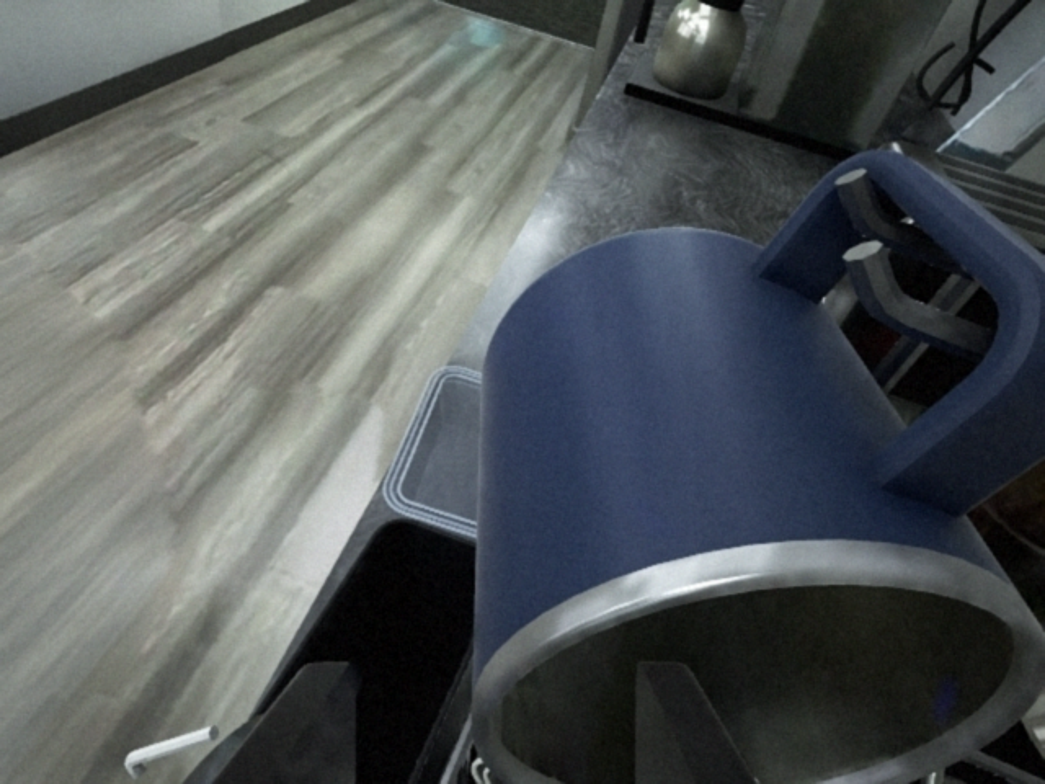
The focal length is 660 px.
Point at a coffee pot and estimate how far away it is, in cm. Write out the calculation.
Location: (709, 67)
Edge pixels: (663, 32), (741, 56)
Span in pixels = √((741 − 663)² + (56 − 32)²) = 82 px
Physical span ≈ 14.8 cm
Depth = focal length × physical span / span in pixels = 660 × 14.8 / 82 = 119.1 cm
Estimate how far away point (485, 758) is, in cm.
11.2
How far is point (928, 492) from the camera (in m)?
0.09
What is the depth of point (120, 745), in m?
1.02
